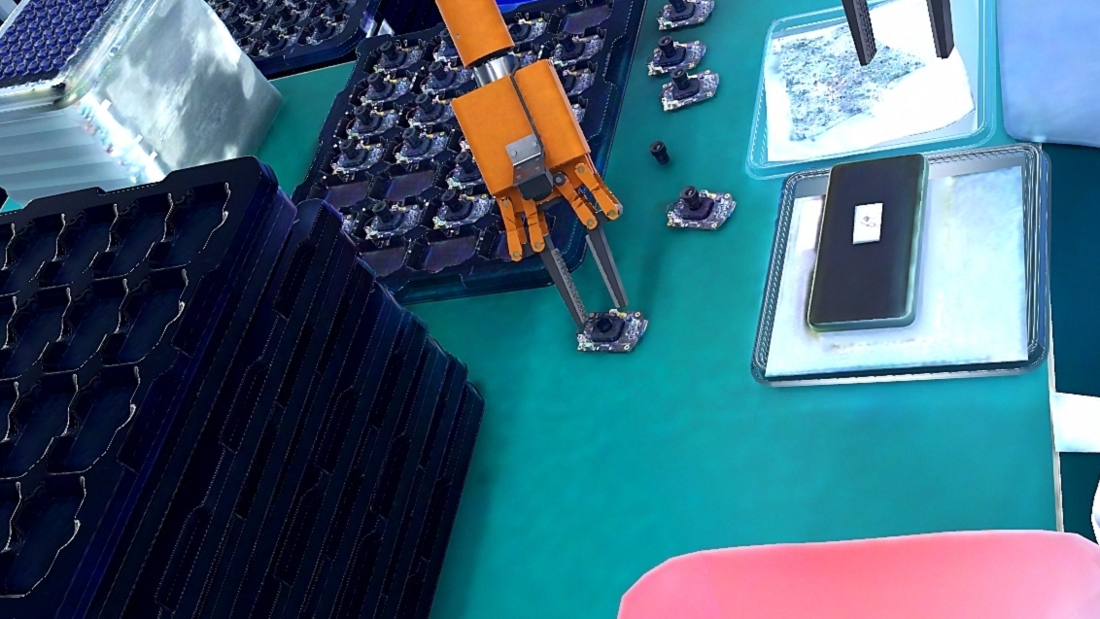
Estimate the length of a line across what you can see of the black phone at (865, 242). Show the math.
Real size: about 8.2 cm
Opposite edges: (819, 238), (922, 247)
Size in pixels = sqrt((922 - 819)^2 + (247 - 238)^2) = 103 px
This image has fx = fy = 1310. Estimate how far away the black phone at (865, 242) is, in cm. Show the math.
Distance from the camera = focal length * real size / size in pixels = 1310 * 8.2 / 103 = 104.3 cm
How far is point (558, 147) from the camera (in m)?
1.022
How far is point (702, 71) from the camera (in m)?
1.249
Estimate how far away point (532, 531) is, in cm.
96.9
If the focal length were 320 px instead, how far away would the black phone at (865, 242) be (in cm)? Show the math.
Distance from the camera = focal length * real size / size in pixels = 320 * 8.2 / 103 = 25.5 cm
